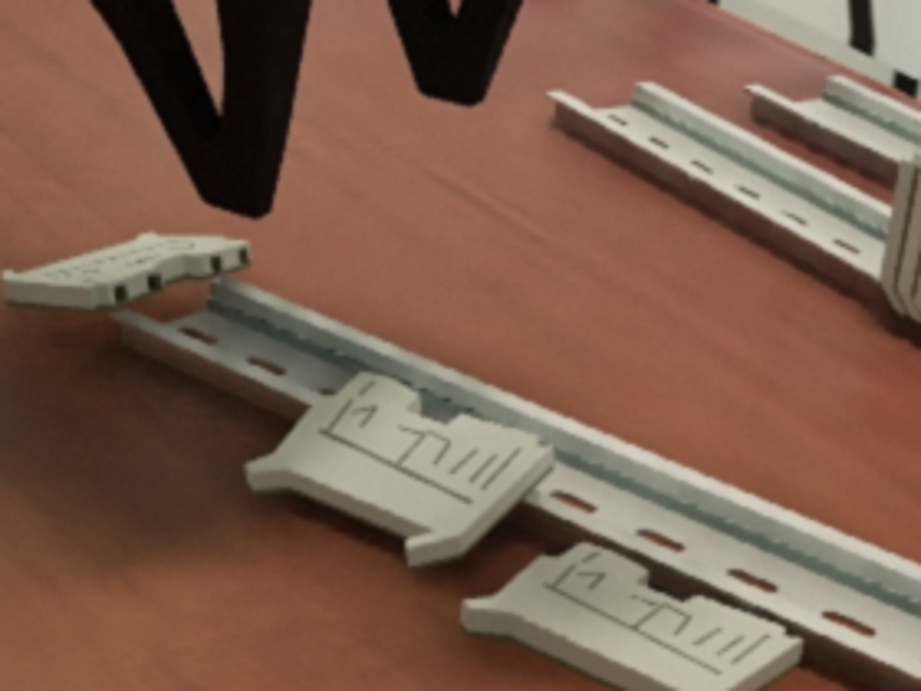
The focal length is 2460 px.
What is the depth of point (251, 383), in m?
0.487
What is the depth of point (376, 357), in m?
0.503
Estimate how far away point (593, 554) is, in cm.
43.0
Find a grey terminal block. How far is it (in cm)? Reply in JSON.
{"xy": [87, 278], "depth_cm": 51.2}
